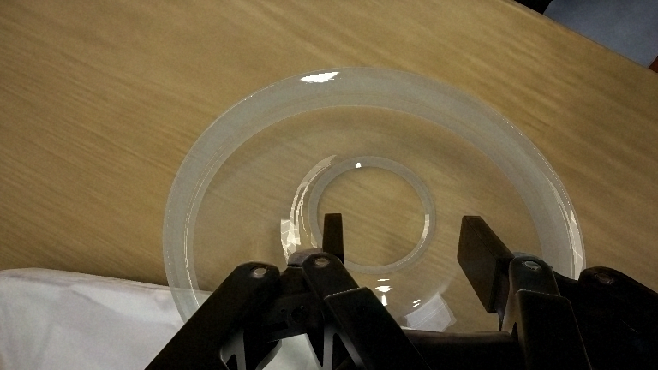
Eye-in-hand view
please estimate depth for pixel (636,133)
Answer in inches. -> 7.8
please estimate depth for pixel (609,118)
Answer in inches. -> 7.8
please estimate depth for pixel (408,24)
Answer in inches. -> 7.9
